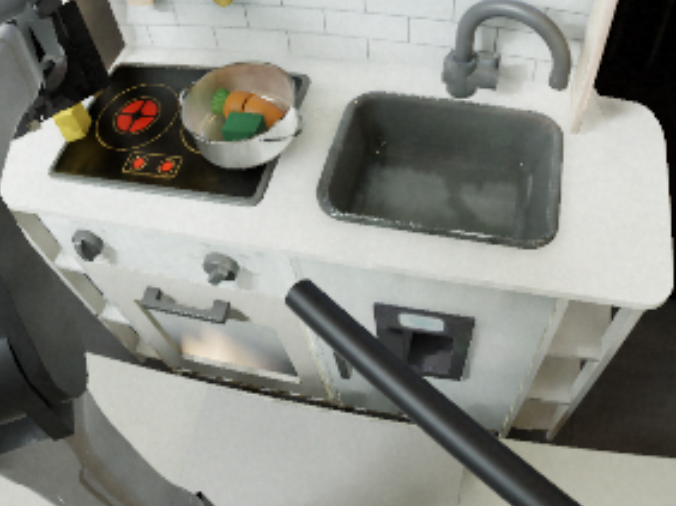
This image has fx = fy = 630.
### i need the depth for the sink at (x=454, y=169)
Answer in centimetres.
About 69.8 centimeters from the camera.

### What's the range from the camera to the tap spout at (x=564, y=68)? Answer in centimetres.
56.3 centimeters, roughly.

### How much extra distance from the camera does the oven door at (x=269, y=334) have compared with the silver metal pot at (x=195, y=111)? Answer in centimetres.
It's 19.6 centimeters farther away.

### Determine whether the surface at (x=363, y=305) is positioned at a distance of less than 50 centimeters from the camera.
no

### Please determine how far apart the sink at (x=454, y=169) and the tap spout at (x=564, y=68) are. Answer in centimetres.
Just about 18.2 centimeters.

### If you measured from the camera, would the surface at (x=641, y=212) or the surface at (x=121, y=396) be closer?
The surface at (x=641, y=212) is closer to the camera.

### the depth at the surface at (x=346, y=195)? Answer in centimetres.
The surface at (x=346, y=195) sits about 66.9 centimeters away.

